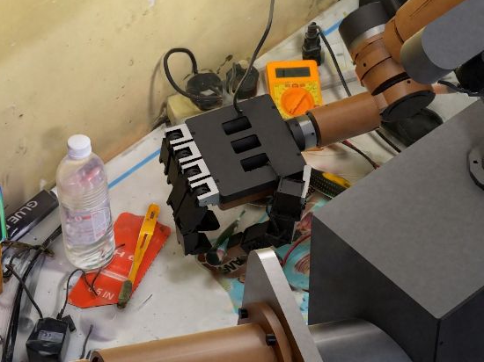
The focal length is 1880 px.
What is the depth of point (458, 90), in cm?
159.0
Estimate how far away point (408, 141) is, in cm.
257.1
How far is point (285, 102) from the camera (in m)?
2.583
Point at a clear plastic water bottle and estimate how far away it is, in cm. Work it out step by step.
Position in the image: (89, 179)
Edges: (59, 214), (110, 208)
Size in pixels = √((110 − 59)² + (214 − 208)²) = 51 px
Physical size ≈ 6.5 cm
Distance = focal length × physical size ÷ size in pixels = 1880 × 6.5 ÷ 51 = 239.6 cm
